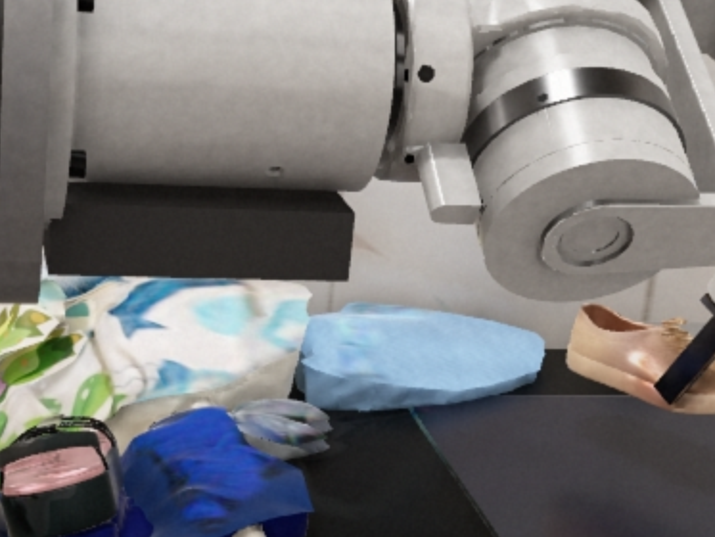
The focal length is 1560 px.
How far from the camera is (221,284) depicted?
1311mm

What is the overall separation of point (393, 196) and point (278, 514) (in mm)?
479

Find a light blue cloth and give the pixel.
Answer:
(374, 336)

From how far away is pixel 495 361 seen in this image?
137.9 cm

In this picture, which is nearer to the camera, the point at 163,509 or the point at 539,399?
the point at 163,509

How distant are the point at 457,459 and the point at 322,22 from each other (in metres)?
0.70

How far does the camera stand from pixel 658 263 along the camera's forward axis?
59.8 centimetres

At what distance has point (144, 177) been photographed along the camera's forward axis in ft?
1.89

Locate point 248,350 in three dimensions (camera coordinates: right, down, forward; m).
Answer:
(-0.086, 0.064, 1.235)

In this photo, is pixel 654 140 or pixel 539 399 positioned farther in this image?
pixel 539 399

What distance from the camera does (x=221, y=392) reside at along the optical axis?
3.971ft

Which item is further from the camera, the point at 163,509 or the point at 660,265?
the point at 163,509

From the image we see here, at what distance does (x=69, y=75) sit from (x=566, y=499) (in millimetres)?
730

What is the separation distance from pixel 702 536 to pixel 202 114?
0.69m

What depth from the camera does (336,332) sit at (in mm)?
1317

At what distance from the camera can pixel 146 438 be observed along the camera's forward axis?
3.628ft

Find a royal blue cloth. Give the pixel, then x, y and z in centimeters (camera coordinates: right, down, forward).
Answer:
(221, 486), at (-9.1, 14.5, 104.3)

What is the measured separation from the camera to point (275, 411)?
1.21m

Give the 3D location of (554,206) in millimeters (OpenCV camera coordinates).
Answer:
(72, -23, 566)
